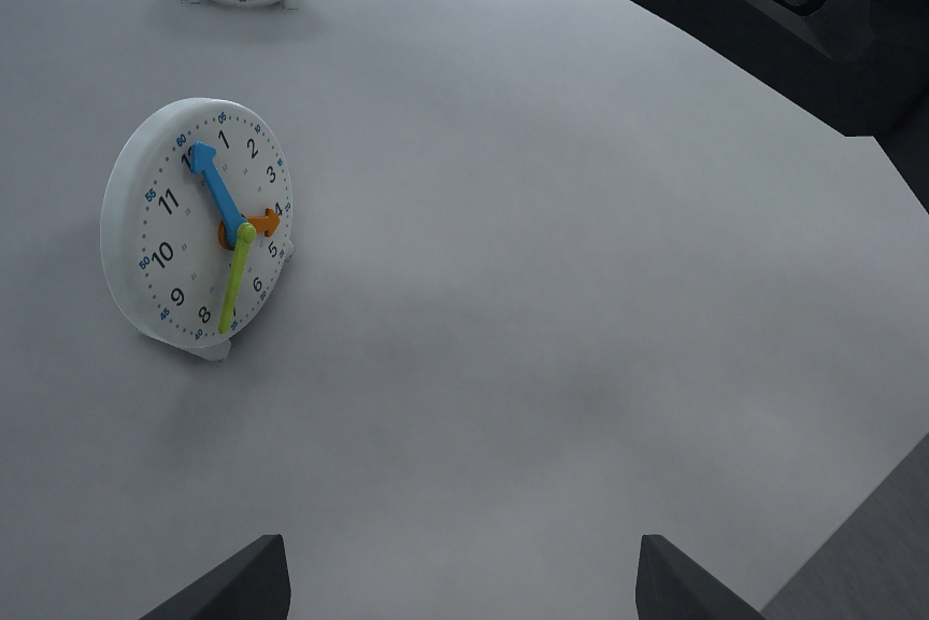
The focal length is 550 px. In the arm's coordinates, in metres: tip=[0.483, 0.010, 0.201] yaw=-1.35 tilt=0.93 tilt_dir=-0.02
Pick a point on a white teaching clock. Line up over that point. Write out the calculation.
White teaching clock: at (195, 215)
Going straight down, the gripper lands at: (362, 607)
Offset right in the image ≈ -0.078 m
Offset up in the image ≈ 0.116 m
Image right, in the arm's axes = (cos(yaw), sin(yaw)) = (cos(-1.35), sin(-1.35)) = (0.219, -0.976)
Image up, in the arm's axes = (-sin(yaw), cos(yaw)) = (0.976, 0.219)
Move = offset right · image right + offset up · image up = -0.078 · (0.219, -0.976) + 0.116 · (0.976, 0.219) = (0.096, 0.102) m
New position = tip + move = (0.483, 0.010) + (0.096, 0.102) = (0.579, 0.112) m
Length of the move = √(0.096² + 0.102²) = 0.140 m
Lined up already (within 0.02 m)? 0.140 ≥ 0.02, so no
